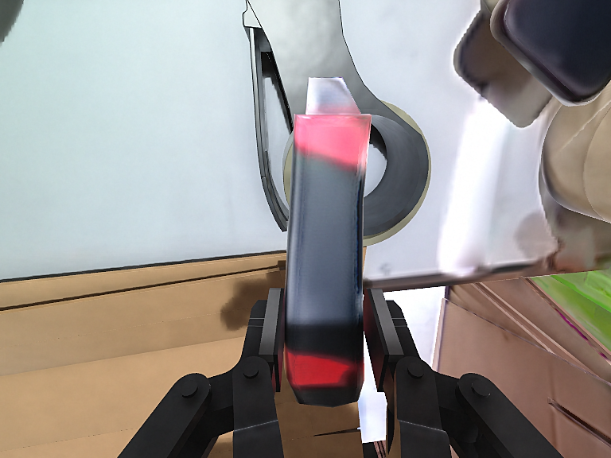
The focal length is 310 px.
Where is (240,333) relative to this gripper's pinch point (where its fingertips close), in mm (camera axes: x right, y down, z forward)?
(-72, 65, 161)

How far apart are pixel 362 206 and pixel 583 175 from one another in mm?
196

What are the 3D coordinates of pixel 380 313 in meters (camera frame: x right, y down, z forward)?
(0.030, 0.034, 0.122)

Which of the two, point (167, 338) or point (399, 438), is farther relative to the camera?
point (167, 338)

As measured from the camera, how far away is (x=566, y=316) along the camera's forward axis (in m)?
0.249

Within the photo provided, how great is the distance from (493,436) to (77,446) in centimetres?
43.8

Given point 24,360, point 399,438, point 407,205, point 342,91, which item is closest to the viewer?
point 399,438

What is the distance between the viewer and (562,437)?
0.219 metres

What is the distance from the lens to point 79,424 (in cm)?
32.8

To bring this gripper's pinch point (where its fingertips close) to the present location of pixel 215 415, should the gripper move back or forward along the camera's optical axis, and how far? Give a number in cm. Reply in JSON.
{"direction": "back", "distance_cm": 4.4}

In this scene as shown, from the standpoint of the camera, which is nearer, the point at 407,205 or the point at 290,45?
the point at 290,45

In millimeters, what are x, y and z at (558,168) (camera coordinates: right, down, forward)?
(193, -46, 234)

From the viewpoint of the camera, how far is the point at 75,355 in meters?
0.287

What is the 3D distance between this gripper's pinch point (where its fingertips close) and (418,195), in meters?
0.097

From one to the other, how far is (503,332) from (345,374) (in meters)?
0.212

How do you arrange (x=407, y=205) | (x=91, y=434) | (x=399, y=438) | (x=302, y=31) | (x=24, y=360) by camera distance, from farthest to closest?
(x=91, y=434) → (x=24, y=360) → (x=407, y=205) → (x=302, y=31) → (x=399, y=438)

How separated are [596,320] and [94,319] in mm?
447

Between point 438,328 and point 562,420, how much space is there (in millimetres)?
185

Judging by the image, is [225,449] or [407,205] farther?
[225,449]

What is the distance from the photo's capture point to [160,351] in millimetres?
305

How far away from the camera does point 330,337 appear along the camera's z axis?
0.435 feet

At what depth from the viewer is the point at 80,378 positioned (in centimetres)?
30.8

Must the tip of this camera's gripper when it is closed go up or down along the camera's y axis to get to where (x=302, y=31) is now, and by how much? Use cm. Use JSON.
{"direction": "up", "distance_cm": 13.6}

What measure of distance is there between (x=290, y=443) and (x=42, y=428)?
269 mm

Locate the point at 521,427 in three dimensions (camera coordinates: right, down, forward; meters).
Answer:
(0.060, 0.055, 0.085)

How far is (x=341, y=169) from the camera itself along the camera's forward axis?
110 mm

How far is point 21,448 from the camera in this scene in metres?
0.333
